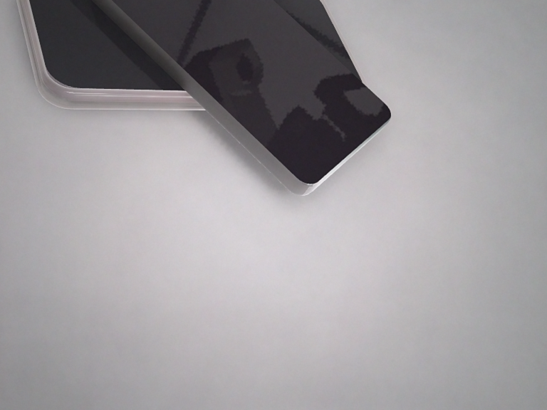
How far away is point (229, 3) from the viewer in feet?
0.944

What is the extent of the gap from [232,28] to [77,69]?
71 millimetres

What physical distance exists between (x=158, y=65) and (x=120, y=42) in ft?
0.057

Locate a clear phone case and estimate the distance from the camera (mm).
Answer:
[58,94], 234 mm

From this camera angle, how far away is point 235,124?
0.250 metres

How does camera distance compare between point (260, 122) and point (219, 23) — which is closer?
point (260, 122)

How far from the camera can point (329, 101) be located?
11.01 inches

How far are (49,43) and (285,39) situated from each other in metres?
0.102

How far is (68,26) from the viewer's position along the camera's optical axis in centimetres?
25.2

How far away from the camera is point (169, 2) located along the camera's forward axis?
0.271 meters

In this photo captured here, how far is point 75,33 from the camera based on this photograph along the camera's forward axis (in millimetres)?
251

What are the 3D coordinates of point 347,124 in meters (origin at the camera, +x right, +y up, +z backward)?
(0.031, 0.034, -0.276)

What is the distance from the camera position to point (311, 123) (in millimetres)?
267

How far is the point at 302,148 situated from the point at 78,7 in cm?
10.5

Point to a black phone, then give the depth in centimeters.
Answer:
(304, 90), 27.7 centimeters

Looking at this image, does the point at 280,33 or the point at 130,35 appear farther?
the point at 280,33

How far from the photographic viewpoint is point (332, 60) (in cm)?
29.7

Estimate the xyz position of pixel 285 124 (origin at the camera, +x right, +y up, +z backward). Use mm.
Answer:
(5, 32, -260)
